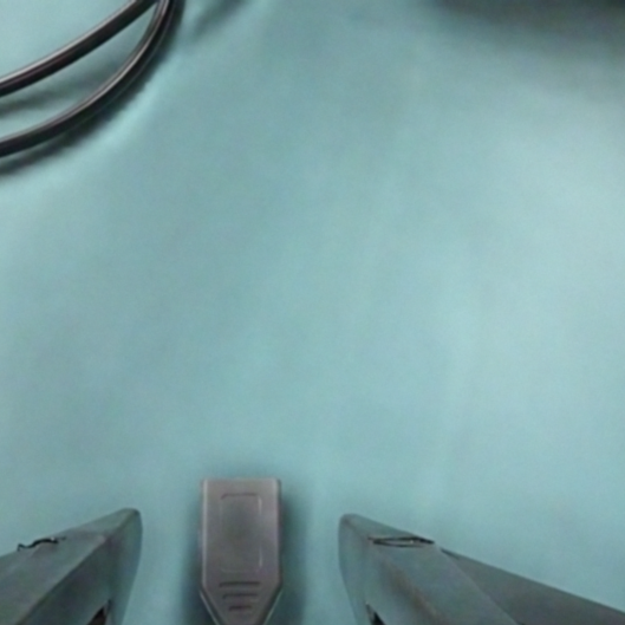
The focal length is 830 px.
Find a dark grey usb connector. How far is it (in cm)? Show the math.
Position in the image: (228, 541)
Edge pixels: (198, 565), (283, 565)
Apparent span = 283 - 198 = 85 px
Real span ≈ 1.7 cm
Distance from the camera = focal length * real span / apparent span = 830 * 1.7 / 85 = 16.6 cm
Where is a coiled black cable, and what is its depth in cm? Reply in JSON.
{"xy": [92, 43], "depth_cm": 22.5}
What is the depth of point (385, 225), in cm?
21.7
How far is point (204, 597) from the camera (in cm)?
16.8
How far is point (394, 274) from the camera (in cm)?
21.1
